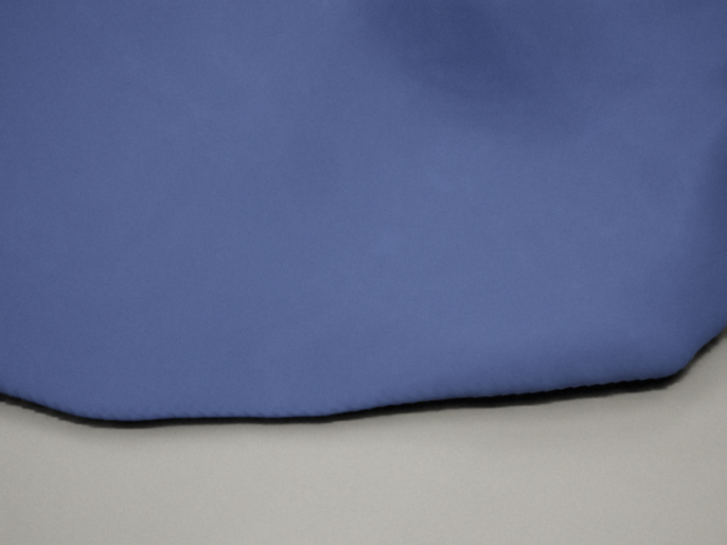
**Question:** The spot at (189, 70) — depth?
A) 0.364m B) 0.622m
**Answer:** B

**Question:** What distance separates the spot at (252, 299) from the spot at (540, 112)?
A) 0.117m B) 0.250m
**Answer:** A

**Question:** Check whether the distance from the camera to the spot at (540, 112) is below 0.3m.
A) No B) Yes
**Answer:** A

